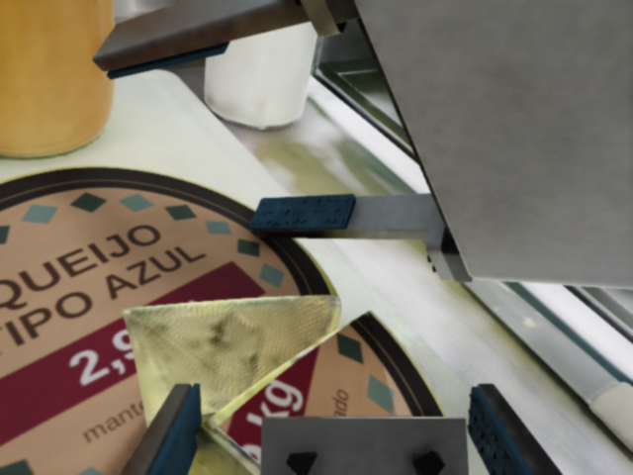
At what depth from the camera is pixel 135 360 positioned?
0.233 meters

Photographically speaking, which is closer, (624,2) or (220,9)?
(624,2)

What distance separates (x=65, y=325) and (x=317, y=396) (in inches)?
3.87

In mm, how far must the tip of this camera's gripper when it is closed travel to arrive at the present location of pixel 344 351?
32

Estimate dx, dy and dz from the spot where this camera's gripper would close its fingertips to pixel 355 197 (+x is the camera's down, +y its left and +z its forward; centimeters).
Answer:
(-7.9, -1.2, 5.5)

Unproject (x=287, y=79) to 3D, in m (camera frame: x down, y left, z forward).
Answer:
(-0.151, 0.028, 0.496)

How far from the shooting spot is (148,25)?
0.170 meters

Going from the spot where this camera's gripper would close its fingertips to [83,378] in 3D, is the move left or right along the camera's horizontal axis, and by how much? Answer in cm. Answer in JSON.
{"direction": "left", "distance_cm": 8.8}

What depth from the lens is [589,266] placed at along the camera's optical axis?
0.576 ft

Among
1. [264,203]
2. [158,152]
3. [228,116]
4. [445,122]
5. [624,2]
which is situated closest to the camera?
[624,2]

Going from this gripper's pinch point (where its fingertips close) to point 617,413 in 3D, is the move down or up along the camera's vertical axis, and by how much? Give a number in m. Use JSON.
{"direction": "down", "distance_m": 0.054}

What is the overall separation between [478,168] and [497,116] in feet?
0.072

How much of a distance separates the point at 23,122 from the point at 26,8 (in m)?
0.079

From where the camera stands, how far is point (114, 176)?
262 millimetres

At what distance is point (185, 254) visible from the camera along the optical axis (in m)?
0.233

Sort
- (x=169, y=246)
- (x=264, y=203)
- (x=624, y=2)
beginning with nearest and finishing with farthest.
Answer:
1. (x=624, y=2)
2. (x=169, y=246)
3. (x=264, y=203)

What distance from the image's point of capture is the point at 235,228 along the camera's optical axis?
26.0cm

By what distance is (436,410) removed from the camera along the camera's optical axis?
20.5 cm

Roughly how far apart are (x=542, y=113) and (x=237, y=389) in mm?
202

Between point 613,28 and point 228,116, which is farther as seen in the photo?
point 228,116

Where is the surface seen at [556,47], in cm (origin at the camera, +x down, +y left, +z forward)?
(-4.1, -5.1, 11.0)

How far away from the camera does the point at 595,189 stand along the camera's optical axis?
0.143 metres

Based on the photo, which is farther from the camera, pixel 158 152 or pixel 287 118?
pixel 287 118

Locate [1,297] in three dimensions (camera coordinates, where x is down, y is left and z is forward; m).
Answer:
(0.023, 0.121, 0.198)

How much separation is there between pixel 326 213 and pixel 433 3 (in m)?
0.133

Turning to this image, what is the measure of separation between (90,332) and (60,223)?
0.063m

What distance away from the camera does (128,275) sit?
0.218 meters
